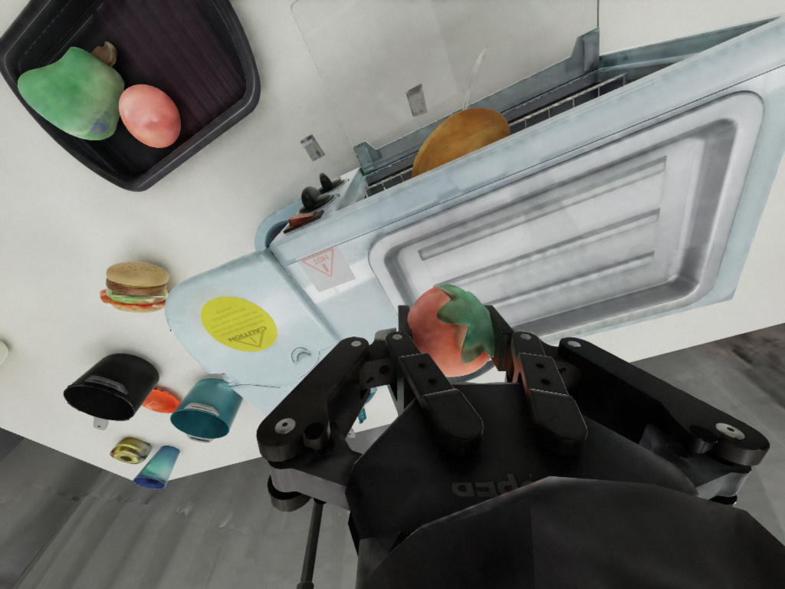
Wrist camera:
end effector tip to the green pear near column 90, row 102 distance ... 15.9 inches
